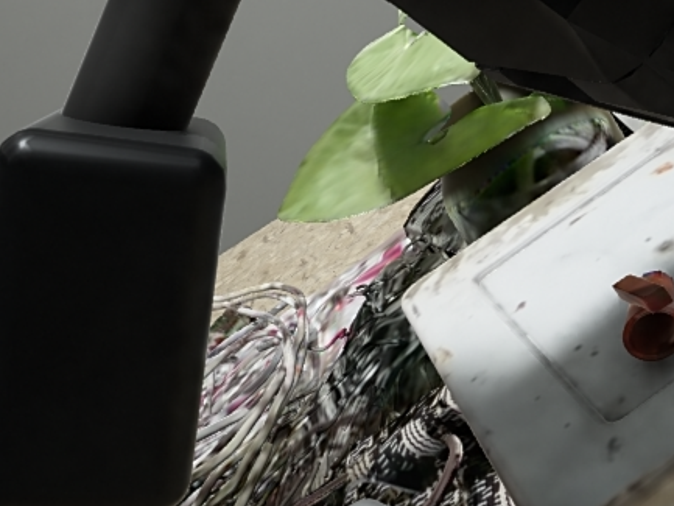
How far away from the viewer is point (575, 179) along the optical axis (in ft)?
0.93

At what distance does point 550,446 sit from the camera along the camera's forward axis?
0.18m

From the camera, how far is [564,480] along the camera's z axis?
0.17 metres

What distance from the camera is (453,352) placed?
0.24 metres

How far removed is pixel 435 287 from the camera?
0.28m

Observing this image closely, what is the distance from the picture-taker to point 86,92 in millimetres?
115

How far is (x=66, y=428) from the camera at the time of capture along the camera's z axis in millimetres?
107

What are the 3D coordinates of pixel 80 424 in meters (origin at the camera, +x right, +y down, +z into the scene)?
(-0.026, 0.018, 0.107)

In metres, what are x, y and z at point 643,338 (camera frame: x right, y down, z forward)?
(0.063, 0.018, 0.188)

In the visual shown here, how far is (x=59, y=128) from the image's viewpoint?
106 millimetres

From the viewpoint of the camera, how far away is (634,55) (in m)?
0.09

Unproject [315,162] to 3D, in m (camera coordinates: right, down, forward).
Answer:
(-0.009, -0.040, 0.424)
